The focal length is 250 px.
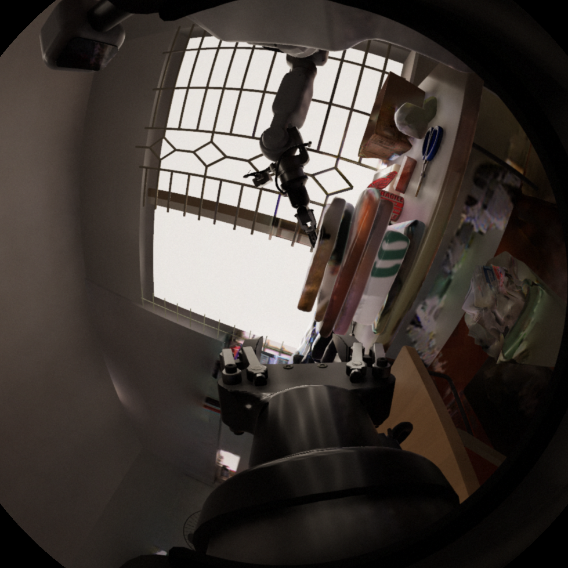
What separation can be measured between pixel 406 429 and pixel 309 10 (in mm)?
337

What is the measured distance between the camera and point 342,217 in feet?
1.354

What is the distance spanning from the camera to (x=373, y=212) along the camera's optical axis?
374mm

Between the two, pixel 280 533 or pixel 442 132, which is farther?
pixel 442 132

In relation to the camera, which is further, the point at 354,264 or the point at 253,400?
the point at 354,264

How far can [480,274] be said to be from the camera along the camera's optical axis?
50.3 cm

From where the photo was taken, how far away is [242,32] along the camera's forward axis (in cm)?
20.0

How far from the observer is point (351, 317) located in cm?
44.8

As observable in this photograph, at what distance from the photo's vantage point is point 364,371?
117 millimetres

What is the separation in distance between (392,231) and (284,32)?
34.5 cm

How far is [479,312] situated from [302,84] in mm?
714

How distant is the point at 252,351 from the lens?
147mm

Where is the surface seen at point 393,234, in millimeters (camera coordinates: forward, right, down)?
(382, 182, -82)

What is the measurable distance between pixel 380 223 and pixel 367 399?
0.344 metres

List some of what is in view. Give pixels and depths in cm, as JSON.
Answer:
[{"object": "flat package", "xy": [346, 277], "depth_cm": 42.4}, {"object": "reddish-brown block", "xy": [408, 169], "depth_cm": 50.9}, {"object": "white packet", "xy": [347, 216], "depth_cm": 42.5}]

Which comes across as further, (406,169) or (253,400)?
(406,169)

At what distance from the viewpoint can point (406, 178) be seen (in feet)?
1.722

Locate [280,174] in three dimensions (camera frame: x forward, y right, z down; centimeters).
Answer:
(55.5, -0.8, -26.0)
